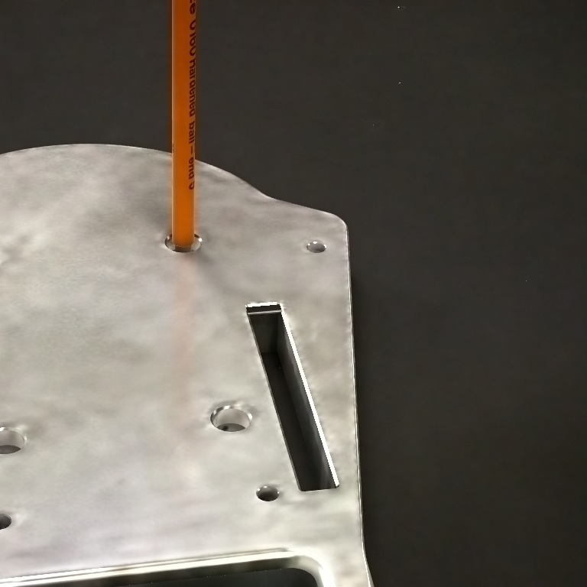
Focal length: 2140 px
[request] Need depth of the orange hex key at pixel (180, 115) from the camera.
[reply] 71.4cm
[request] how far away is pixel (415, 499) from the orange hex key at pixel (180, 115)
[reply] 15.2cm
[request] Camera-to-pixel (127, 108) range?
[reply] 86.2cm
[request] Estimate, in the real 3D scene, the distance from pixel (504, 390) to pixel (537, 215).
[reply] 11.0cm
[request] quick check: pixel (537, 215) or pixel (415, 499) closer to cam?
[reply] Pixel (415, 499)
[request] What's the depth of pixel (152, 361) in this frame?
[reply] 69.2cm
